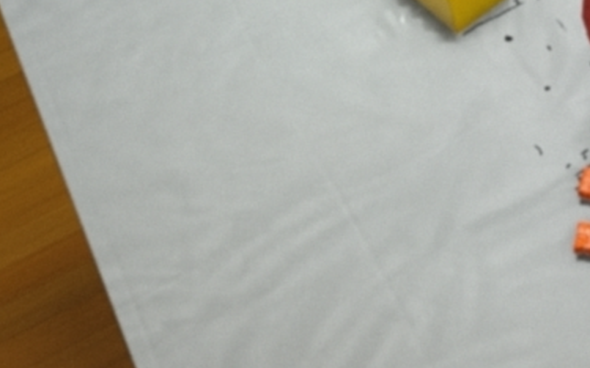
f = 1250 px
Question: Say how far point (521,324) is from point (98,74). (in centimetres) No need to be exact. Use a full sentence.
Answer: Measured point to point, point (521,324) and point (98,74) are 38 cm apart.

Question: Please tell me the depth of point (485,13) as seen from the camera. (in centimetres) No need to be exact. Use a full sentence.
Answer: Along the camera's viewing axis, point (485,13) is 87 cm out.

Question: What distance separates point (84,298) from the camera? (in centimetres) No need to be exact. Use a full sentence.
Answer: The picture puts point (84,298) at a depth of 175 cm.

